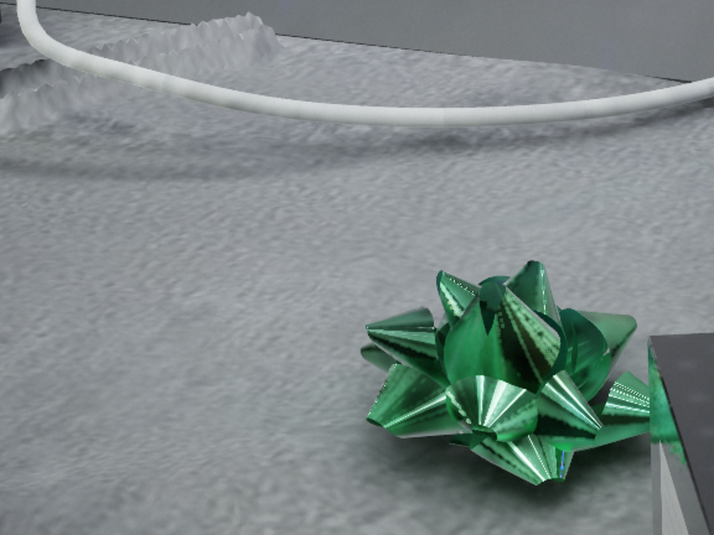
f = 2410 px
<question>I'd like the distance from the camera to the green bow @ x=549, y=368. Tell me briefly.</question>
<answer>0.495 m, roughly.</answer>
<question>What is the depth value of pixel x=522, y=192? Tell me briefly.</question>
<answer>That's 0.635 m.</answer>
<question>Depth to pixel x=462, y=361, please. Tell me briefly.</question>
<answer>It's roughly 0.509 m from the lens.</answer>
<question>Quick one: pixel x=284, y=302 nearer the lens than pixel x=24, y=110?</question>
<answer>yes</answer>
